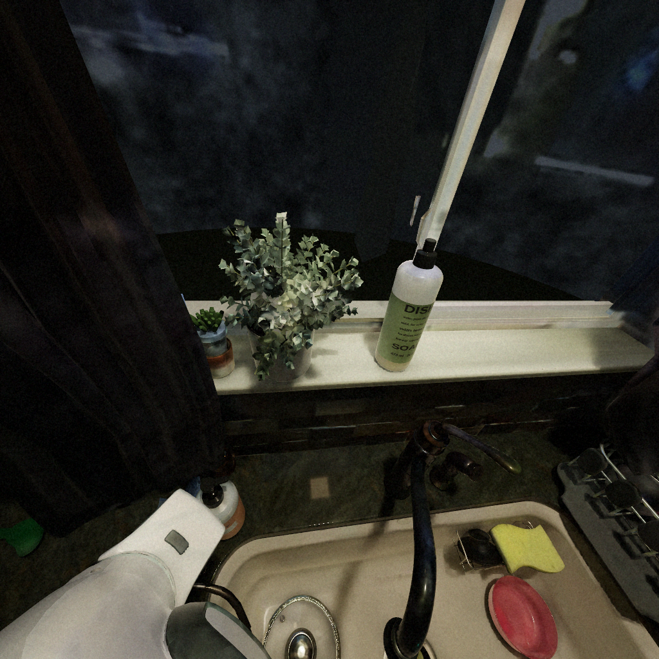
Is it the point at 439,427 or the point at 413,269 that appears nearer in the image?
the point at 413,269

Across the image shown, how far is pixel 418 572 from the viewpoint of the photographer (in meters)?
0.254

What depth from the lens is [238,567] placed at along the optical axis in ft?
1.523

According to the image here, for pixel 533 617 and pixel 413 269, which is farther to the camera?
pixel 533 617

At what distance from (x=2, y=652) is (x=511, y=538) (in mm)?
747

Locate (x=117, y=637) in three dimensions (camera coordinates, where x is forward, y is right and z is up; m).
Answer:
(0.122, -0.100, -0.145)

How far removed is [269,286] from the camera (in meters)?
0.266

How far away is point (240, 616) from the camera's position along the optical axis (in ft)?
0.815

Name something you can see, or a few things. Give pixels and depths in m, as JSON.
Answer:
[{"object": "faucet spout", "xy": [423, 589], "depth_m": 0.243}, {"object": "grey dish rack", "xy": [598, 511], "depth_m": 0.535}, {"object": "green utensil", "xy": [27, 531], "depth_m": 0.439}, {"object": "dish soap bottle", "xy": [405, 295], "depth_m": 0.348}, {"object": "pink bowl", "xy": [524, 632], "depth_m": 0.555}, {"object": "potted plant", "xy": [282, 342], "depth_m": 0.339}]

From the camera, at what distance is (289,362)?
0.308 m

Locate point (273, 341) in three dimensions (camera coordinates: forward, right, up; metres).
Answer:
(0.306, -0.066, -0.014)

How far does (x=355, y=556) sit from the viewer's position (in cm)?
56.2

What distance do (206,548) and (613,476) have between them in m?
0.754

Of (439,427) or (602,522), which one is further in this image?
(602,522)

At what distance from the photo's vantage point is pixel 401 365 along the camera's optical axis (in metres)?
0.423

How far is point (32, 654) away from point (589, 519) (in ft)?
2.648

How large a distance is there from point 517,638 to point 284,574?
0.510 m

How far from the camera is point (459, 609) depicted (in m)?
0.582
